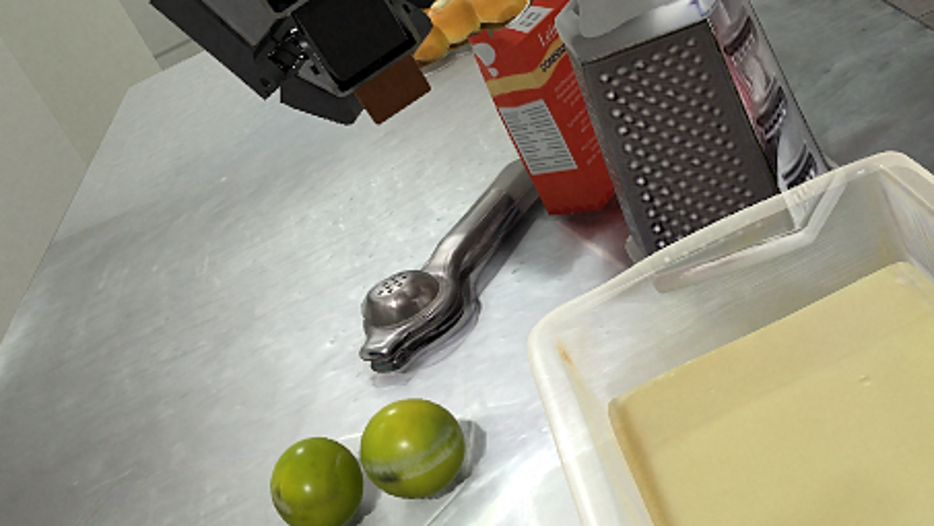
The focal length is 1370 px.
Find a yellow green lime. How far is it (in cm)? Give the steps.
Position in the image: (427, 448)
Opposite edges: (360, 448), (465, 448)
Span in the image = 465 - 360 = 105 px
Physical span: about 5.1 cm
Depth = focal length * physical span / span in the image = 1370 * 5.1 / 105 = 66.5 cm
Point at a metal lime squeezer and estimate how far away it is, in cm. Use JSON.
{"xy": [405, 314], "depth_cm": 82.0}
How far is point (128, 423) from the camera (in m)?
0.910
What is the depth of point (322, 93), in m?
0.578
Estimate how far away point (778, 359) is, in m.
0.589
